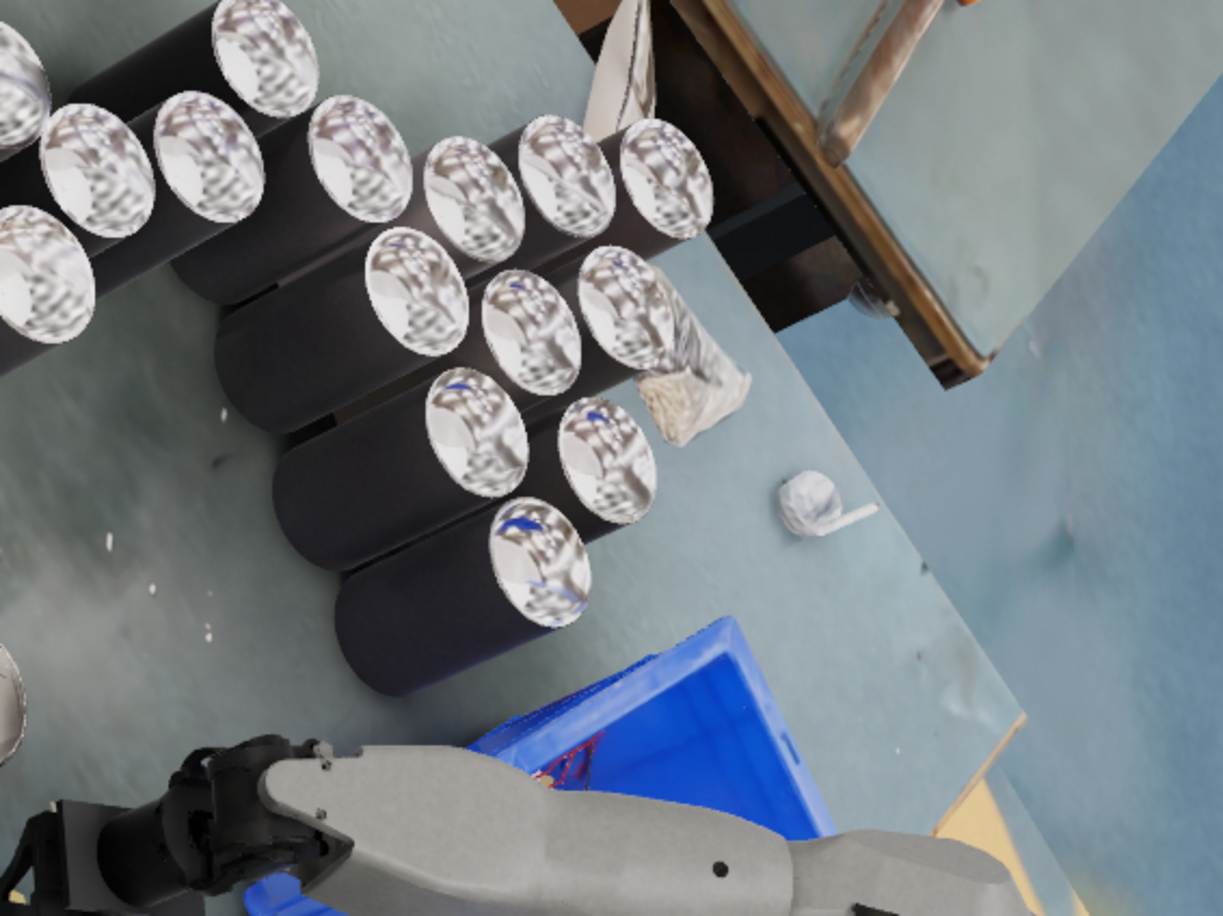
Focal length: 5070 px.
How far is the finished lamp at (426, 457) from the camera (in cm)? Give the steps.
Real span ≈ 17.7 cm
Opposite edges: (283, 529), (518, 412)
Apparent span = √((518 - 283)² + (529 - 412)²) = 263 px
Distance = focal length × real span / apparent span = 5070 × 17.7 / 263 = 341.2 cm
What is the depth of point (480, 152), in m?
3.39
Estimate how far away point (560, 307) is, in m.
3.39
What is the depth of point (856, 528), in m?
3.77
